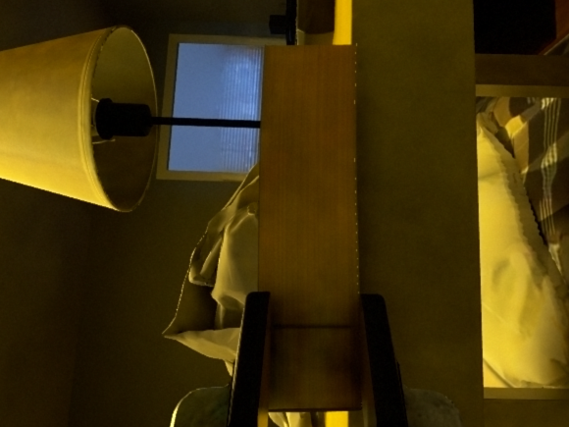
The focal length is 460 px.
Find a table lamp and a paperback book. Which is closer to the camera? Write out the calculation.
Table lamp: pixel (62, 103), depth ≈ 47.3 cm
Paperback book: pixel (316, 289), depth ≈ 13.0 cm
Comparison: 13.0 < 47.3
Answer: paperback book
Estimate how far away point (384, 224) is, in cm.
17.2
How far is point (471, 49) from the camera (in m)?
0.181
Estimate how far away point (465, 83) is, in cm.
18.0
